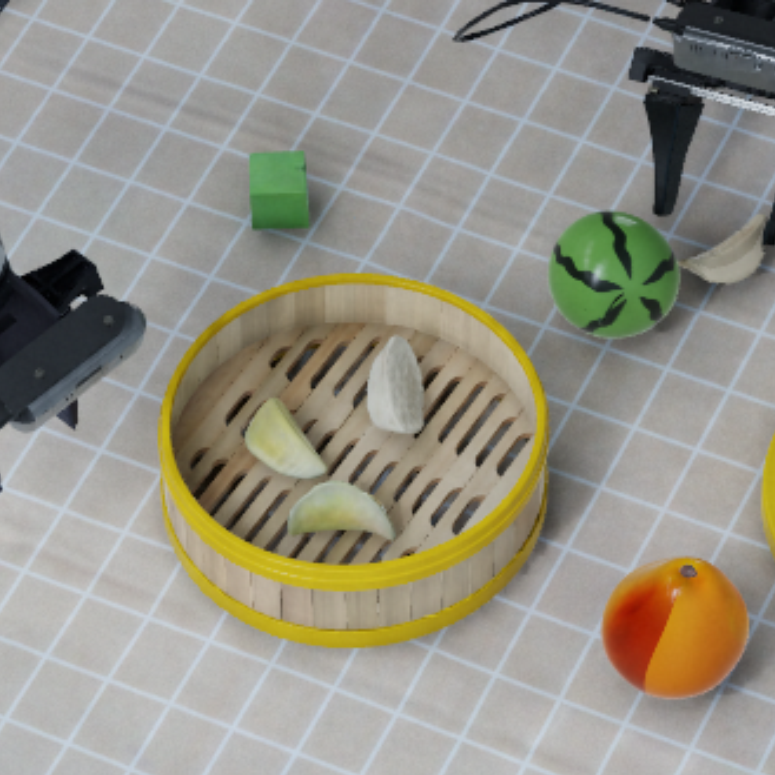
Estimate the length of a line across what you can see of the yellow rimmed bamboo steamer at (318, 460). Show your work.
Real size ≈ 21.4 cm
Edge pixels: (160, 460), (546, 460)
Size in pixels = 546 - 160 = 386 px
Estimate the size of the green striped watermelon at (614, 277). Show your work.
Real size ≈ 7.6 cm
Edge pixels: (565, 228), (659, 322)
Size in pixels = √((659 - 565)² + (322 - 228)²) = 133 px
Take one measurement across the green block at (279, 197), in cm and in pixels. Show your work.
Real size ≈ 4.6 cm
Edge pixels: (279, 150), (279, 228)
Size in pixels = 228 - 150 = 78 px
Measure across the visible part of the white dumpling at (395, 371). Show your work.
Real size ≈ 5.6 cm
Edge pixels: (395, 337), (395, 432)
Size in pixels = 432 - 337 = 95 px
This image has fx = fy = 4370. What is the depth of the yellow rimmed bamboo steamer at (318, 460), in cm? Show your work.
Depth = focal length · real size / size in pixels = 4370 · 21.4 / 386 = 242.3 cm
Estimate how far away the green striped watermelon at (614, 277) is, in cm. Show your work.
Depth = focal length · real size / size in pixels = 4370 · 7.6 / 133 = 249.7 cm
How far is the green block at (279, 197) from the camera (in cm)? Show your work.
Depth = focal length · real size / size in pixels = 4370 · 4.6 / 78 = 257.7 cm
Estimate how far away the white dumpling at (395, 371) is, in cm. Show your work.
Depth = focal length · real size / size in pixels = 4370 · 5.6 / 95 = 257.6 cm
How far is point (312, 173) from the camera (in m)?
2.64
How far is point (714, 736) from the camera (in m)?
2.38
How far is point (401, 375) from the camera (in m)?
2.48
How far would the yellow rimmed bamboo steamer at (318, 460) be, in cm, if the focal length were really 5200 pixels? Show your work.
Depth = focal length · real size / size in pixels = 5200 · 21.4 / 386 = 288.3 cm
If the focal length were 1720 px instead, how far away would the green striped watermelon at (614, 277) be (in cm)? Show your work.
Depth = focal length · real size / size in pixels = 1720 · 7.6 / 133 = 98.3 cm
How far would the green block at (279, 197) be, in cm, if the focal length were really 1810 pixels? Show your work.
Depth = focal length · real size / size in pixels = 1810 · 4.6 / 78 = 106.7 cm
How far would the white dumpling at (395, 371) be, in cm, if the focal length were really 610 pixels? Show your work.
Depth = focal length · real size / size in pixels = 610 · 5.6 / 95 = 36.0 cm
